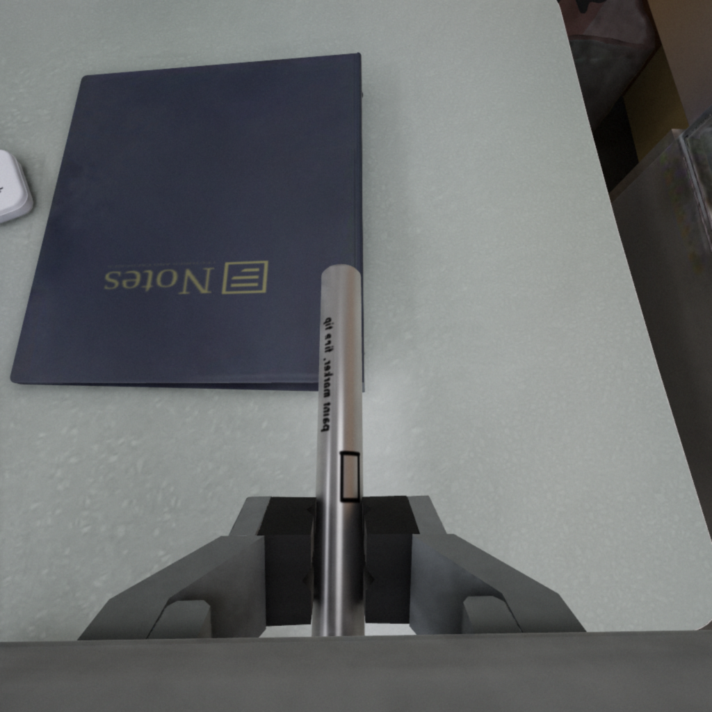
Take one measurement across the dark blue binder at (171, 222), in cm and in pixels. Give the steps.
Physical size ≈ 25.9 cm
Endpoints: (47, 222), (363, 222)
Size in the image = 363 − 47 = 316 px
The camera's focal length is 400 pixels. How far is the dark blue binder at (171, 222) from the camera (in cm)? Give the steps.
Distance from the camera = focal length × physical size ÷ size in the image = 400 × 25.9 ÷ 316 = 32.8 cm
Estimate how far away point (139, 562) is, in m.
0.27
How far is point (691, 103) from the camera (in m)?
0.43
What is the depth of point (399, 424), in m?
0.30
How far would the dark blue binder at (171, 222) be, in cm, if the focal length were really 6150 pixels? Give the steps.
Distance from the camera = focal length × physical size ÷ size in the image = 6150 × 25.9 ÷ 316 = 504.1 cm
